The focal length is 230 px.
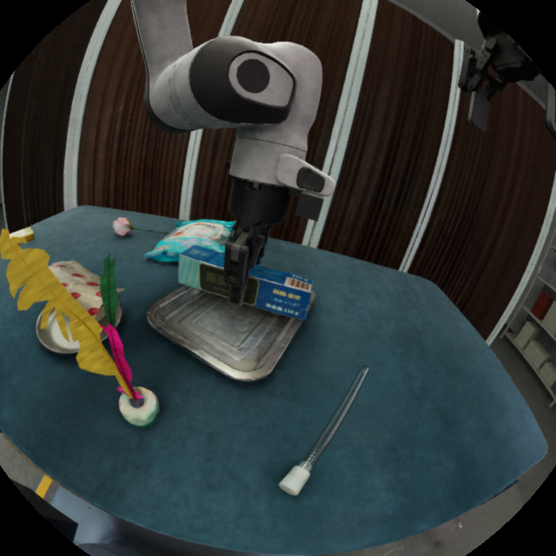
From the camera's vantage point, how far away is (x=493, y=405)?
232 mm

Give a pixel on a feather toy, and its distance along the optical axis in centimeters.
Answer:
(30, 271), 6.8 centimeters

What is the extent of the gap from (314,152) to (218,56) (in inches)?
22.93

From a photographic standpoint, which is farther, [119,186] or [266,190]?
[119,186]

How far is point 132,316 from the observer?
0.274m

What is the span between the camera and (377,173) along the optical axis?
64.7 centimetres

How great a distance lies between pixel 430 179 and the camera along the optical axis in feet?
2.225

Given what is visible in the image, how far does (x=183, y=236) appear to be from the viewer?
17.07 inches

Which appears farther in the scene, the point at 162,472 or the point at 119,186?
the point at 119,186

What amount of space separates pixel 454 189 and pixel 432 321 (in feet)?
1.872

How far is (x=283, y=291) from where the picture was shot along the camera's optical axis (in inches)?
12.25

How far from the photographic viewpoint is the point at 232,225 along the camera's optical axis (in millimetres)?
585

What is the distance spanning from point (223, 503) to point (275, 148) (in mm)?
332

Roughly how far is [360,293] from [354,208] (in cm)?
34.2

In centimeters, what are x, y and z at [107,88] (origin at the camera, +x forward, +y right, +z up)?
(44.4, -59.1, 65.7)

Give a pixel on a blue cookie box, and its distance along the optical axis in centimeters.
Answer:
(294,301), 31.4 centimeters

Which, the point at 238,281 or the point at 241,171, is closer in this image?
the point at 241,171

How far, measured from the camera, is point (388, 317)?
423mm

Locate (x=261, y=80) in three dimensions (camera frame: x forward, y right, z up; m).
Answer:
(0.142, -0.013, 0.164)
